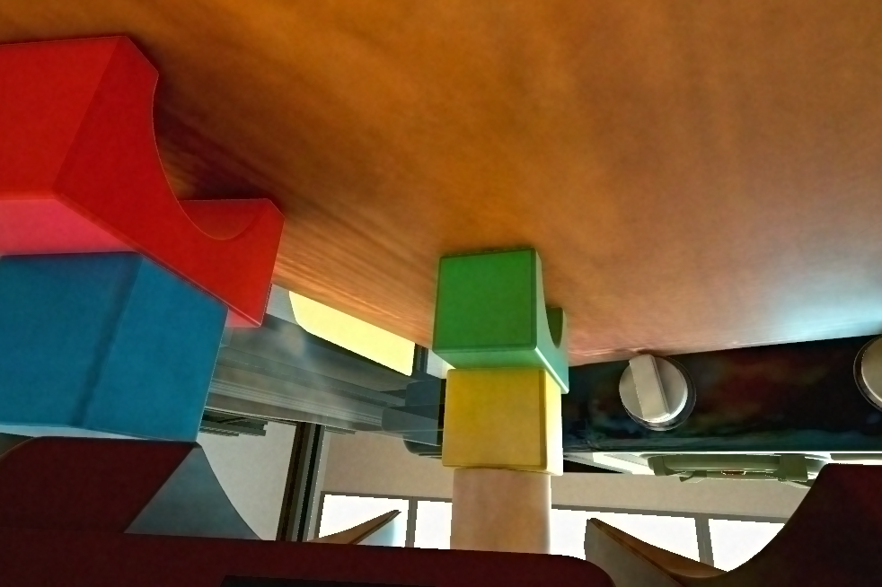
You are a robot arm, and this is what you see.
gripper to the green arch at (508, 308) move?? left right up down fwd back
Head 0.3 cm right, 6.2 cm up and 1.9 cm forward.

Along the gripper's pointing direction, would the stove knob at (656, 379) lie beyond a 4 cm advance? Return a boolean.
true

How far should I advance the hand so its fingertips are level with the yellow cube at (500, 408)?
That'd be 1.2 cm.

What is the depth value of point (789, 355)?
I'd estimate 21.6 cm.

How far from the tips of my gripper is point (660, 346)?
The gap is 12.2 cm.

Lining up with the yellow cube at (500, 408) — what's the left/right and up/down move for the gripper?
0.1 cm right and 3.3 cm up, roughly.

